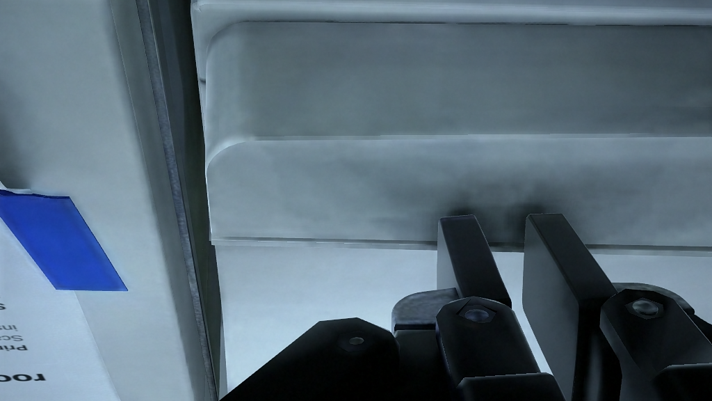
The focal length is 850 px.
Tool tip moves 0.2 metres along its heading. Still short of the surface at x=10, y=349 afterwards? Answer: No.
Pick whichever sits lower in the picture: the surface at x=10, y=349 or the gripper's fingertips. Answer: The surface at x=10, y=349.
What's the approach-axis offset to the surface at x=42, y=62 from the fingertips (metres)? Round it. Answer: 0.05 metres.
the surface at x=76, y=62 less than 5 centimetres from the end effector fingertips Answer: No.
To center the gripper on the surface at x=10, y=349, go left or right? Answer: Left.
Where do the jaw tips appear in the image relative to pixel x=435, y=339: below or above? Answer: Above.
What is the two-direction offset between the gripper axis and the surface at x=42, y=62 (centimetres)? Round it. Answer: Left 10 centimetres and up 3 centimetres.
